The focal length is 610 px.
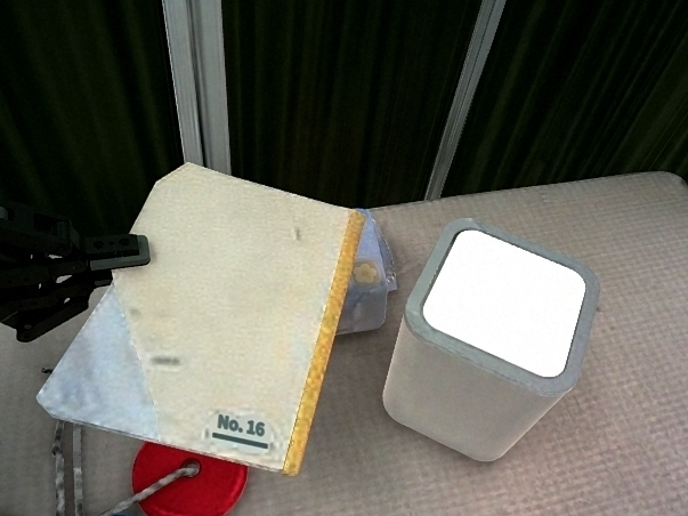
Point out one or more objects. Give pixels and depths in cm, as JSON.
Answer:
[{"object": "white trash bin", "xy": [479, 292], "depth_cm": 49.7}, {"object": "cream book", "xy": [268, 281], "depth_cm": 42.0}]

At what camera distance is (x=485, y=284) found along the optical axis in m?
0.503

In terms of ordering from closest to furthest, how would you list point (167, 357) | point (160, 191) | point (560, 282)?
point (167, 357), point (160, 191), point (560, 282)

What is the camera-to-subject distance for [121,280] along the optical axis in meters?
0.404

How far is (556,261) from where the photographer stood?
529 millimetres

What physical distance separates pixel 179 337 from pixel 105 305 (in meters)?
0.053

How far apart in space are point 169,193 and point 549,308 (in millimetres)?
311

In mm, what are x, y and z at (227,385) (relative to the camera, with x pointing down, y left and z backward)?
(76, 70, -367)

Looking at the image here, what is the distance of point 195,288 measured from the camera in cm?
40.8

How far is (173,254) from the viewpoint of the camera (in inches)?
16.69

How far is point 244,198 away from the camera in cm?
46.7

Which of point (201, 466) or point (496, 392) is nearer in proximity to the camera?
point (496, 392)

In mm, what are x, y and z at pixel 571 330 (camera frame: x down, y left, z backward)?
(57, -179, -484)

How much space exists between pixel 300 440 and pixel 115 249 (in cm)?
17.3

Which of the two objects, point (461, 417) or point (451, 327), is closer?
point (451, 327)

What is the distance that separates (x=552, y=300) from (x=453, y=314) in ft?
0.286

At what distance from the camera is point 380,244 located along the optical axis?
2.342ft

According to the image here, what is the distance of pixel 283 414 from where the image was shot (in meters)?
0.360
